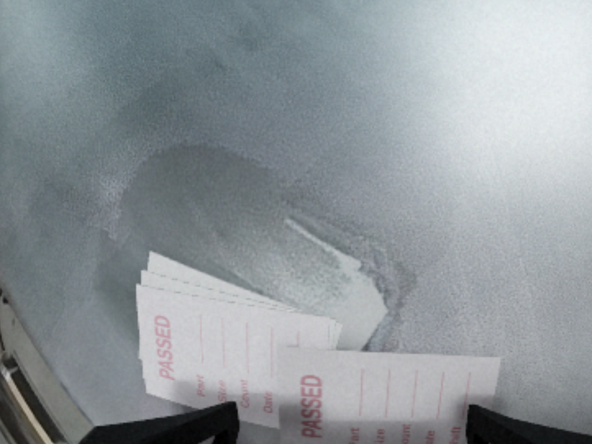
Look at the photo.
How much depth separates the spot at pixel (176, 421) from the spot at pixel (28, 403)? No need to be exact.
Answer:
134 cm
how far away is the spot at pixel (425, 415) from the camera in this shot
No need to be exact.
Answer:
15 cm
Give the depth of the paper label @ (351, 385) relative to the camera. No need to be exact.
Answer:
16 cm
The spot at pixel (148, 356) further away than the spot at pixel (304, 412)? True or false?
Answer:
true
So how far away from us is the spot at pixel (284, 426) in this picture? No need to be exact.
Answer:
16 cm
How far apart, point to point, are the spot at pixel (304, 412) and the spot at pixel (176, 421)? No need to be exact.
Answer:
6 cm
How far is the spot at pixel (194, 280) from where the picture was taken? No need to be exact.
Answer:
18 cm
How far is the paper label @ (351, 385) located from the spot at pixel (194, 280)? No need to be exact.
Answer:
8 cm
